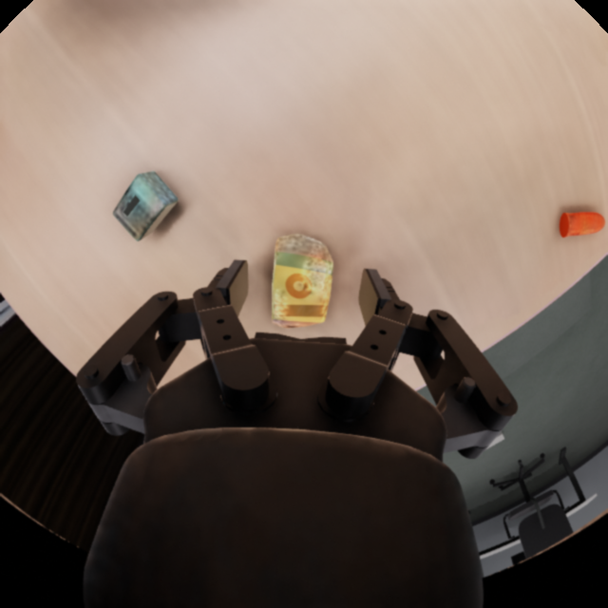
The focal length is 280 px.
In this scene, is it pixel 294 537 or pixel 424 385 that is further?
pixel 424 385

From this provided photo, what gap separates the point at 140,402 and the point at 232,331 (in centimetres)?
3.6

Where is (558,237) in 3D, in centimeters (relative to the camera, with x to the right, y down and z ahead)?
(19.9, -5.2, 15.1)

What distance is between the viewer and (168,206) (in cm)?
14.1

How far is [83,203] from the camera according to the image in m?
0.15

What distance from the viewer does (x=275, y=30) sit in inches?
3.95

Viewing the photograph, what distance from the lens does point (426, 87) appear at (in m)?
0.11

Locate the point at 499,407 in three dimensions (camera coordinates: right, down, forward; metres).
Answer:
(0.058, 0.030, 0.065)

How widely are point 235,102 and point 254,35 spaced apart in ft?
0.14

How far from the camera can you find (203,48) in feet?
0.34

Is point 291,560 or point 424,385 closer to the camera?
point 291,560

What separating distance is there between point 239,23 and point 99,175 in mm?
131

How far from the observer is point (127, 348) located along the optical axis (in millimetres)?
78

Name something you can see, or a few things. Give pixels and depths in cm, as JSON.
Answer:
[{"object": "small yellow wrapped candy", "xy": [312, 265], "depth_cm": 16.1}]

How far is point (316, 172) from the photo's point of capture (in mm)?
144

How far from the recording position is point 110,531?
2.2 centimetres

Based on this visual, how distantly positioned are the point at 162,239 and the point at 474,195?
0.665ft

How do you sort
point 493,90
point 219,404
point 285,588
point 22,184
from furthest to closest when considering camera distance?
point 22,184 > point 493,90 > point 219,404 > point 285,588
